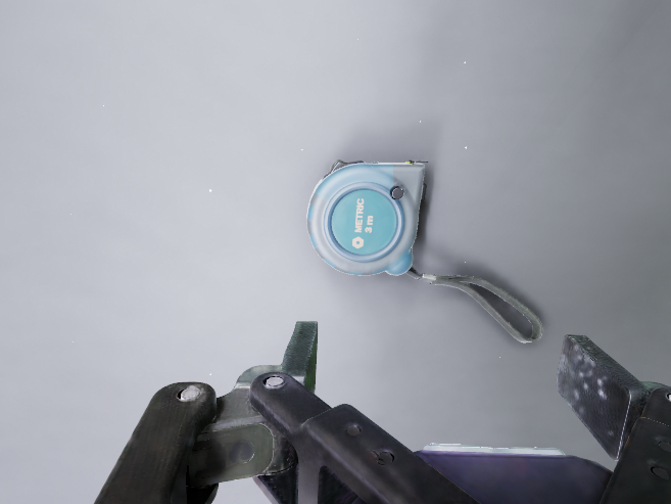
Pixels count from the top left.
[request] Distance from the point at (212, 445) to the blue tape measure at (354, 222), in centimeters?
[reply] 14.4 centimeters
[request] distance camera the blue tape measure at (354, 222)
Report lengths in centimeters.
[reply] 22.6 centimeters
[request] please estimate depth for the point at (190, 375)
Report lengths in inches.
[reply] 11.4 inches
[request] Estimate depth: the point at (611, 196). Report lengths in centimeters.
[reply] 25.0 centimeters
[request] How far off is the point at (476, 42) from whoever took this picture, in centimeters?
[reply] 23.2 centimeters
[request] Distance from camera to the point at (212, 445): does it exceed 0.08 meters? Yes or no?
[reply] Yes
